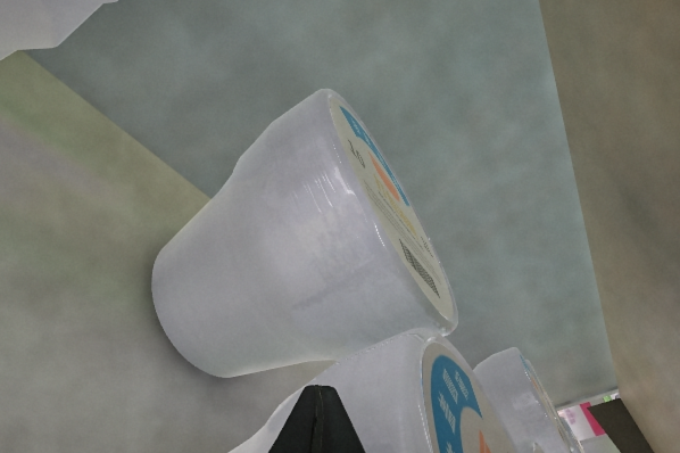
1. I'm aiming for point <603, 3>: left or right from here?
Right
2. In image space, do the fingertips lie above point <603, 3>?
No
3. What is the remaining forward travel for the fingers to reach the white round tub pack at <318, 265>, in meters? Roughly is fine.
0.08 meters
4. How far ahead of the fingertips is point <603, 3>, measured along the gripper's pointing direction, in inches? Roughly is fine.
6 inches
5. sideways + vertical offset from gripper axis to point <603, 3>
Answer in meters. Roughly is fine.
Right: 0.13 meters / up: 0.10 meters
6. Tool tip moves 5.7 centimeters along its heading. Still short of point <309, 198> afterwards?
Yes
